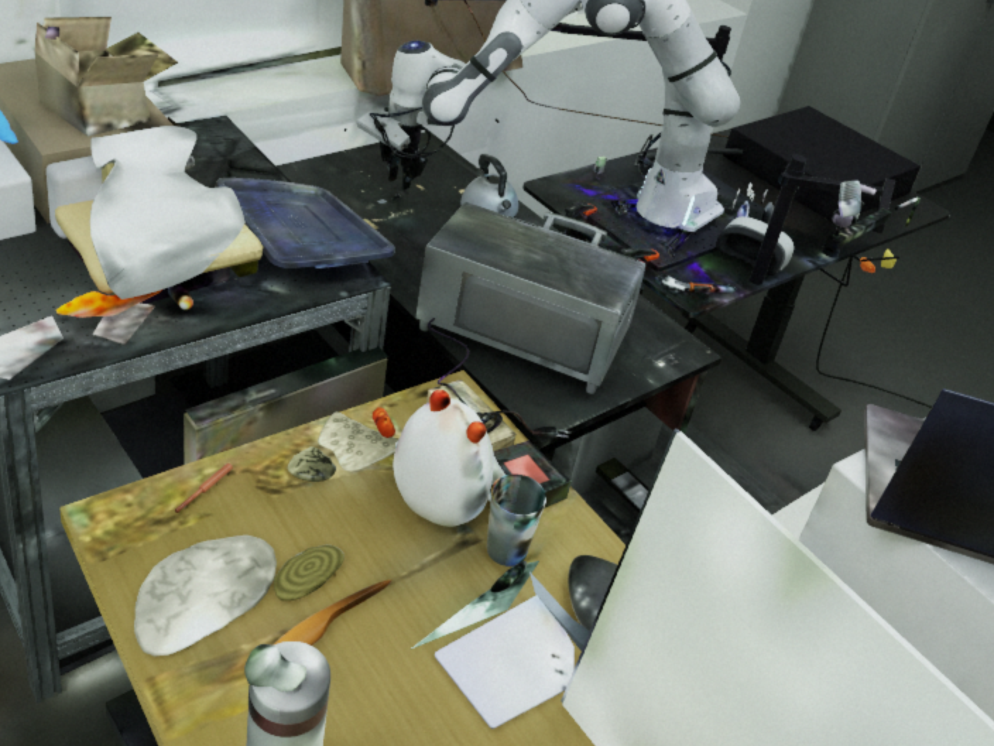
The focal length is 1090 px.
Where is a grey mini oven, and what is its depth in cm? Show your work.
Position in the image: (533, 286)
Opposite edges: (425, 247), (631, 324)
Size in pixels = √((631 - 425)² + (324 - 247)²) = 220 px
Physical size ≈ 42.9 cm
Distance from the camera = focal length × physical size / size in pixels = 1090 × 42.9 / 220 = 212.6 cm
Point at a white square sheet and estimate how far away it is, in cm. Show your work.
Position in the image: (511, 670)
Opposite edges: (488, 623), (535, 706)
Size in pixels = √((535 - 488)² + (706 - 623)²) = 95 px
Physical size ≈ 14.1 cm
Distance from the camera = focal length × physical size / size in pixels = 1090 × 14.1 / 95 = 161.8 cm
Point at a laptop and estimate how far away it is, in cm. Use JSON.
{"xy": [983, 458], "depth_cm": 134.5}
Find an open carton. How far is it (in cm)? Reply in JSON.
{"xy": [102, 81], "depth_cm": 213.5}
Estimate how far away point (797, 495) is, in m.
3.043
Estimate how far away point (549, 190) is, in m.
2.711
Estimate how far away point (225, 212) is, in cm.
207.4
